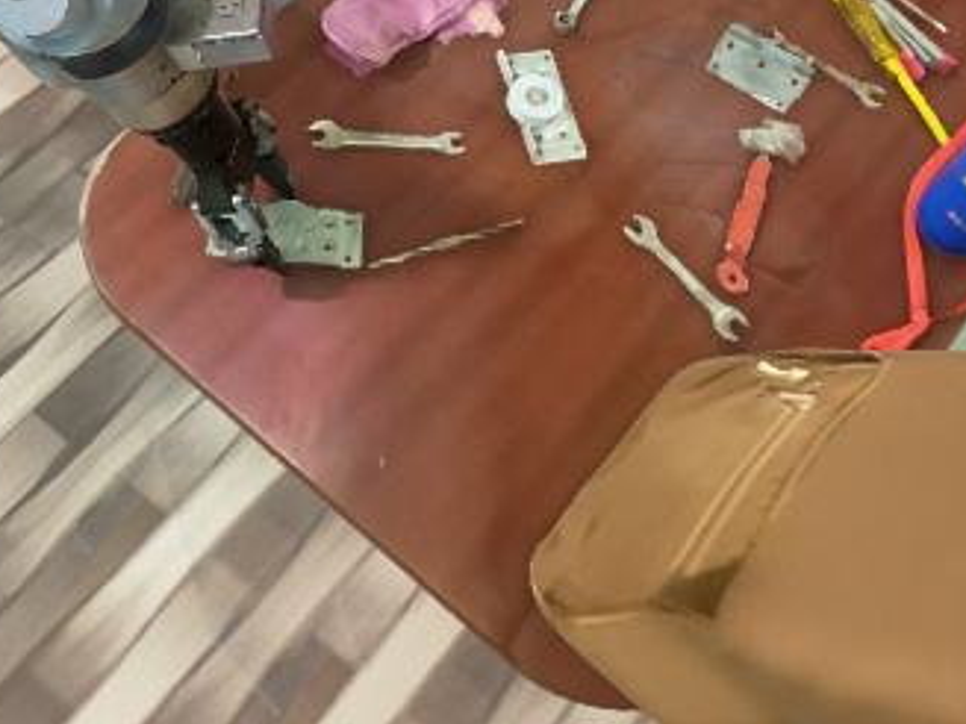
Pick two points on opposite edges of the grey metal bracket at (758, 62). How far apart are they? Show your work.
Real span ≈ 8.5 cm
Endpoints: (722, 40), (803, 89)
Span in pixels = √((803 − 722)² + (89 − 40)²) = 95 px
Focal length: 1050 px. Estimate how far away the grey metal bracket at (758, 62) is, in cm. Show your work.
Depth = focal length × real span ÷ span in pixels = 1050 × 8.5 ÷ 95 = 93.9 cm
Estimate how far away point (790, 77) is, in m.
0.95
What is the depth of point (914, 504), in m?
0.54
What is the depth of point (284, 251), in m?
0.80
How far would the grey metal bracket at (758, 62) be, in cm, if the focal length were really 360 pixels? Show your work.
Depth = focal length × real span ÷ span in pixels = 360 × 8.5 ÷ 95 = 32.2 cm
